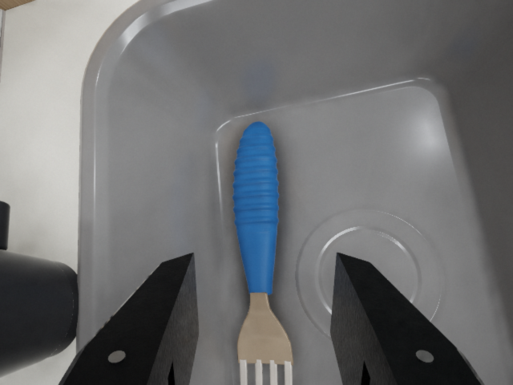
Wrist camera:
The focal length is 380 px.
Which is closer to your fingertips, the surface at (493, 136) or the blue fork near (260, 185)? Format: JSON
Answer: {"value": "blue fork near (260, 185)"}
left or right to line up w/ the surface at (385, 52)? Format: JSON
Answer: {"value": "right"}
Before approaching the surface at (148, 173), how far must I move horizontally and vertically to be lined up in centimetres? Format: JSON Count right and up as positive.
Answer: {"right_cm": -5.0, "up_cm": 1.0}
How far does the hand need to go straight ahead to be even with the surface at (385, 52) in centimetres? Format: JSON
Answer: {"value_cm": 10.0}
